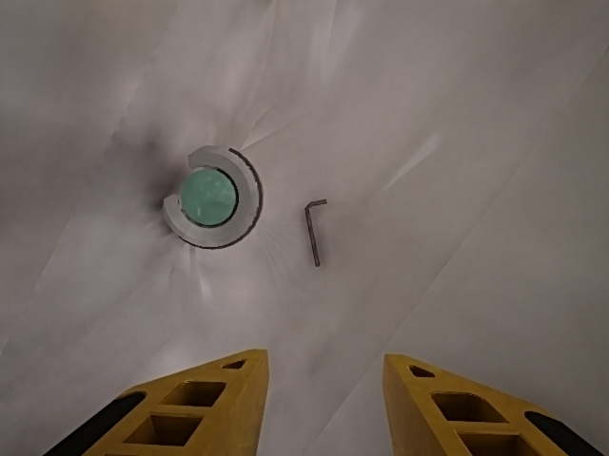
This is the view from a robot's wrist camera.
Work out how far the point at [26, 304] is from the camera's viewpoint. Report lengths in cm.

16.9 cm

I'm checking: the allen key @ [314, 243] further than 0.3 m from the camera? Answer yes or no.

no

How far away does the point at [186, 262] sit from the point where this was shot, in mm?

186 mm

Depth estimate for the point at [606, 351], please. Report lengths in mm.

88 mm

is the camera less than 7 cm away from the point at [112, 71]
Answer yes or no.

no

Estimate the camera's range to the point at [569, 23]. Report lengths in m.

0.140 m

